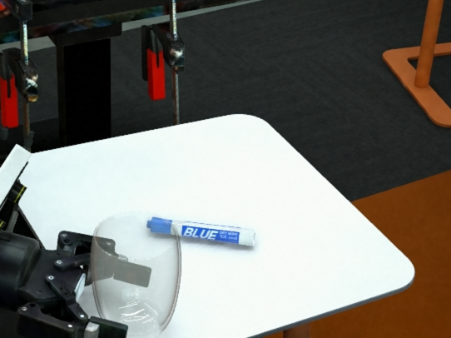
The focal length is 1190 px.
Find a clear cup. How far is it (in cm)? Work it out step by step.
Position in the image: (131, 263)
Endpoints: (90, 276), (180, 276)
Size in the image = 180 - 90 = 90 px
True size: about 8.5 cm
Depth = focal length * true size / size in the image = 1190 * 8.5 / 90 = 112.4 cm
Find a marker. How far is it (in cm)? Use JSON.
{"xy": [215, 234], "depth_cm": 131.0}
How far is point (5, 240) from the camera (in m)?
1.166
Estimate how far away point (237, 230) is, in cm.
130.9
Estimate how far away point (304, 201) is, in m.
1.393
